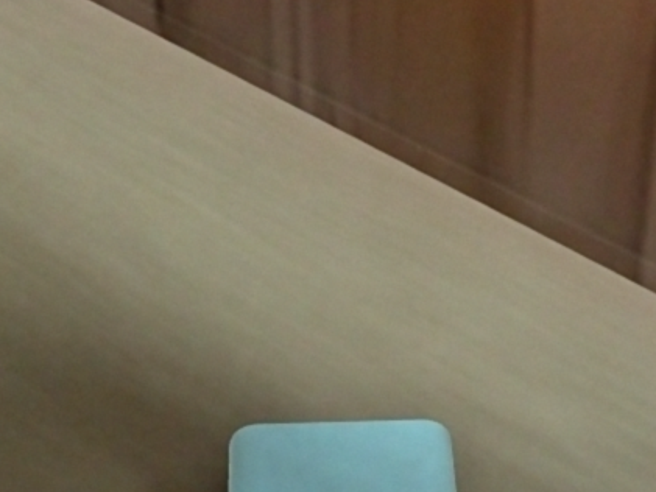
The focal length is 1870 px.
Query: Is point (31, 474) more distant from the camera than 20 cm?
[a] Yes [b] No
Result: a
Query: So is point (304, 421) further from the camera than 60 cm, would you say?
[a] No [b] Yes
Result: a
Query: Compute the norm of the vector from point (19, 24) to point (126, 360).
[a] 12 cm [b] 23 cm
Result: a
Query: Could you tell me how far apart point (485, 326) and point (304, 421) really are?
[a] 3 cm [b] 2 cm [c] 4 cm [d] 1 cm
Result: c
Query: Give me the range from the camera to point (19, 24).
[a] 95 cm [b] 9 cm [c] 44 cm [d] 20 cm
Result: c
Query: What depth does the camera see point (245, 69) at?
[a] 13 cm [b] 6 cm [c] 25 cm [d] 49 cm
Result: d
Query: What distance is point (331, 452) from the camera at?
[a] 48 cm [b] 29 cm
Result: b
